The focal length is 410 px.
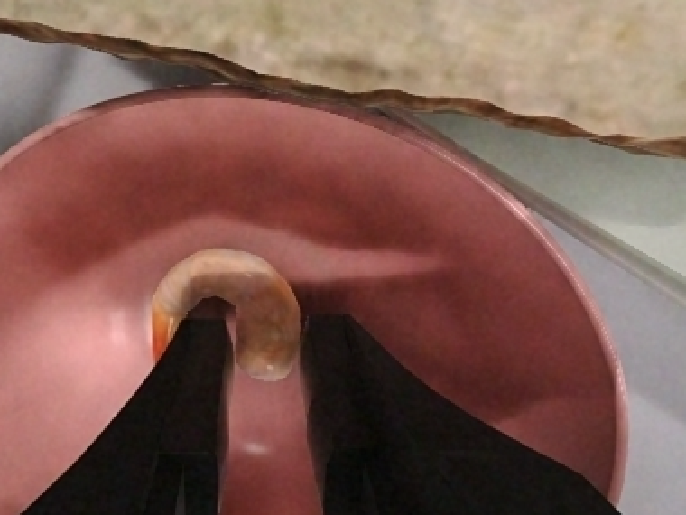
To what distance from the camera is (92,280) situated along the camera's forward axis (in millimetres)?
108

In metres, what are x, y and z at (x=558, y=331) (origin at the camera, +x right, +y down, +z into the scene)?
(0.036, 0.012, 0.084)

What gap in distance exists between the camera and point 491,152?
0.06 m

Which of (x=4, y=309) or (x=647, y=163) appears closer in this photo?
(x=647, y=163)

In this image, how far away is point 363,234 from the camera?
0.12 meters

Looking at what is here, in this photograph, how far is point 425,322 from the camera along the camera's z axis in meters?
0.12

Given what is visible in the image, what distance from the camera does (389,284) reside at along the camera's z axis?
0.400 ft

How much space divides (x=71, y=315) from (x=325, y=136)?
8.7 cm

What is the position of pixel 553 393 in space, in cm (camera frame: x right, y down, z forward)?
(3.8, 2.4, 9.3)

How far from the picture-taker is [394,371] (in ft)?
0.29

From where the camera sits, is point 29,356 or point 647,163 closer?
point 647,163

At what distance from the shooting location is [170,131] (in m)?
0.08

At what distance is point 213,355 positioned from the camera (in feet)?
0.33

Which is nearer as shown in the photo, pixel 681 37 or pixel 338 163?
pixel 681 37

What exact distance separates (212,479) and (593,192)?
78 millimetres

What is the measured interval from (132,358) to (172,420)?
0.176 ft

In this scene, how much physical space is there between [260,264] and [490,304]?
53 millimetres

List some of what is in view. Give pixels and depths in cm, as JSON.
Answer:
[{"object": "shrimp", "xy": [280, 335], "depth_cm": 10.9}]
